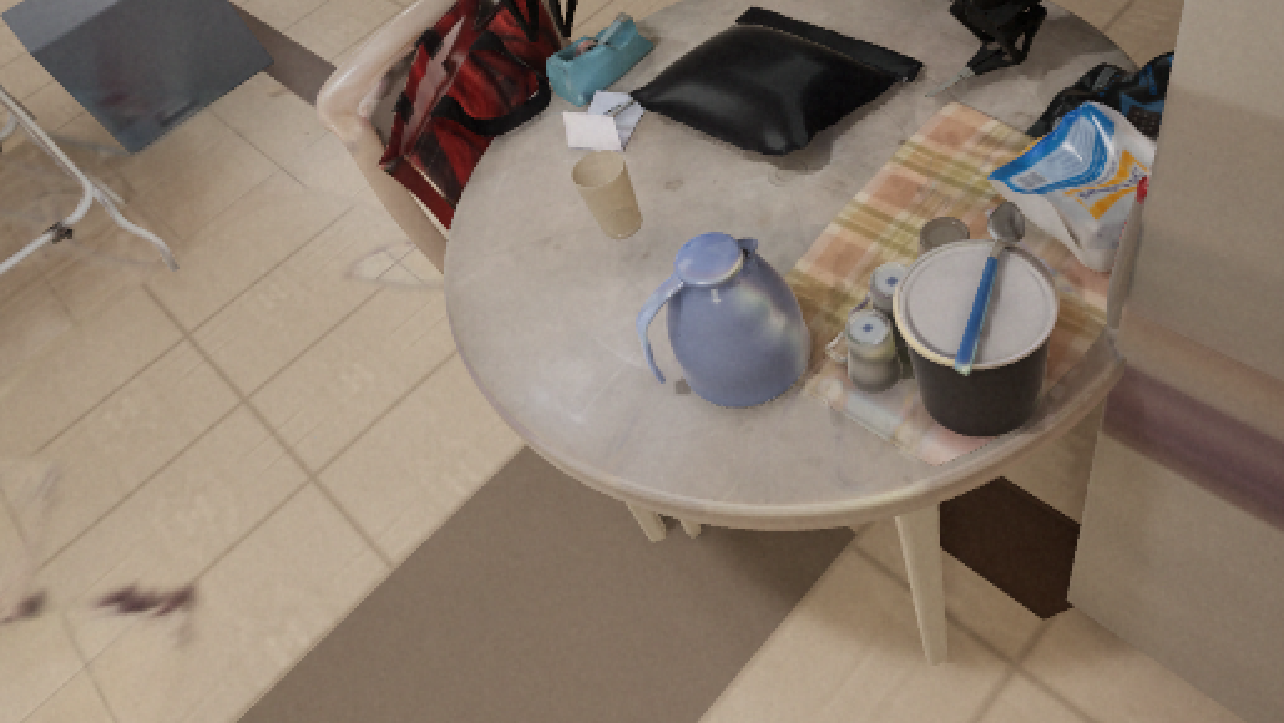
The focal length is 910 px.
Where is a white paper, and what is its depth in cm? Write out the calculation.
Location: (604, 138)
Edges: (563, 118), (637, 122)
Span in pixels = sqrt((637 - 563)^2 + (122 - 118)^2) = 74 px
True span ≈ 10.4 cm
Distance = focal length * true span / span in pixels = 910 * 10.4 / 74 = 127.9 cm
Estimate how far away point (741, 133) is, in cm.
118.1
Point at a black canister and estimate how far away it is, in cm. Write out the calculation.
Location: (1003, 387)
Edges: (917, 391), (1044, 386)
Span in pixels = sqrt((1044 - 917)^2 + (391 - 386)^2) = 127 px
True span ≈ 11.9 cm
Distance = focal length * true span / span in pixels = 910 * 11.9 / 127 = 85.3 cm
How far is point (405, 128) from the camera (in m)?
1.35
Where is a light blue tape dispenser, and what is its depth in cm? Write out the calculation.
Location: (612, 51)
Edges: (553, 90), (638, 30)
Span in pixels = sqrt((638 - 553)^2 + (90 - 30)^2) = 104 px
True span ≈ 15.6 cm
Distance = focal length * true span / span in pixels = 910 * 15.6 / 104 = 136.5 cm
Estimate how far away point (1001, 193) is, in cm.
106.0
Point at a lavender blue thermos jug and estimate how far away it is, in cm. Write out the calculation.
Location: (751, 330)
Edges: (650, 369), (797, 301)
Span in pixels = sqrt((797 - 650)^2 + (369 - 301)^2) = 162 px
True span ≈ 16.9 cm
Distance = focal length * true span / span in pixels = 910 * 16.9 / 162 = 94.9 cm
